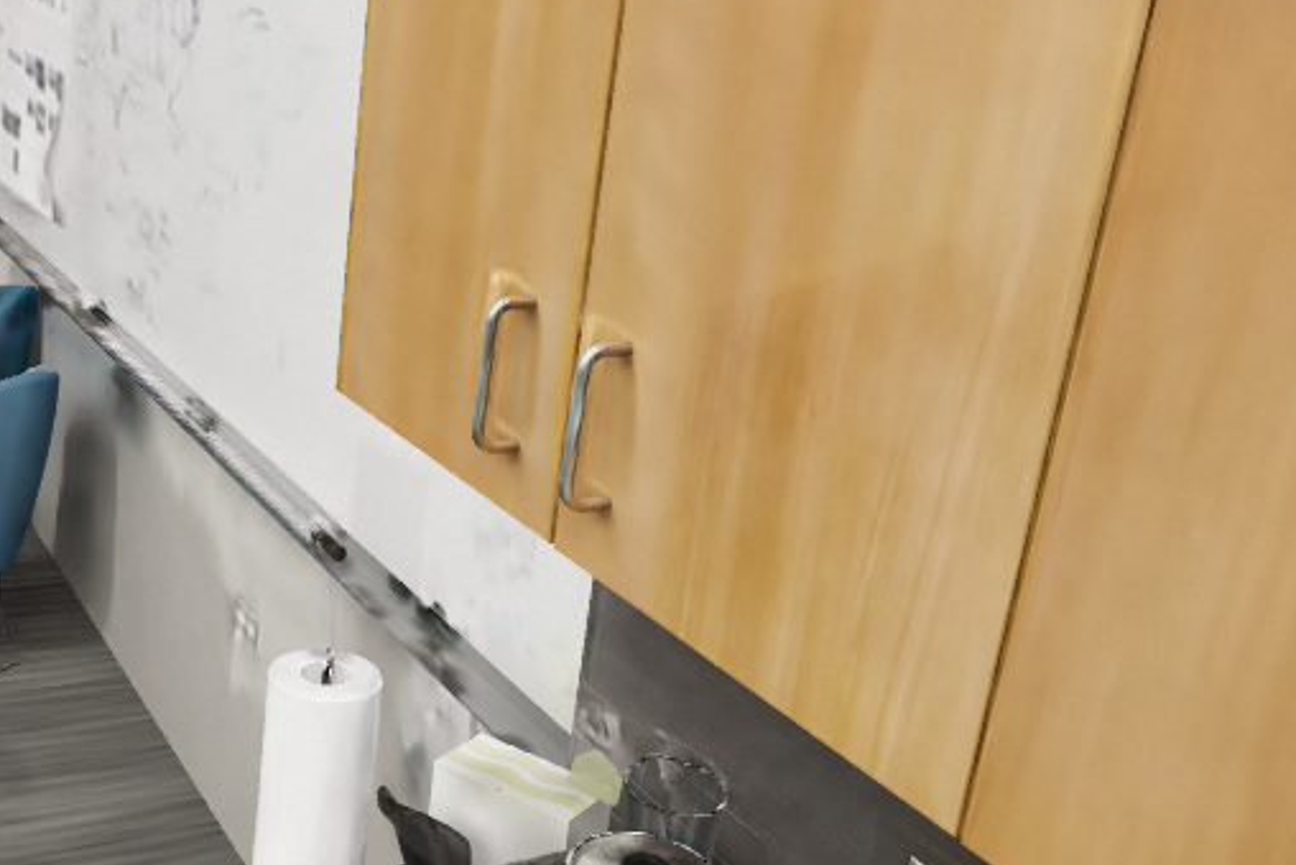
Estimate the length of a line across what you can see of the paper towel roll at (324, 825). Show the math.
Physical size ≈ 9.3 cm
Endpoints: (255, 819), (367, 829)
Size in pixels = √((367 - 255)² + (829 - 819)²) = 112 px
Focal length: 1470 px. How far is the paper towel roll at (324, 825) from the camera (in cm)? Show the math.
Distance from the camera = focal length × physical size / size in pixels = 1470 × 9.3 / 112 = 122.1 cm
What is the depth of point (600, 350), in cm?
84.0
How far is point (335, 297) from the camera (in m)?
2.319
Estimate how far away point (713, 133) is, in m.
0.778
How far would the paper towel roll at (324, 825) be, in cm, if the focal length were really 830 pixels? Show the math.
Distance from the camera = focal length × physical size / size in pixels = 830 × 9.3 / 112 = 68.9 cm
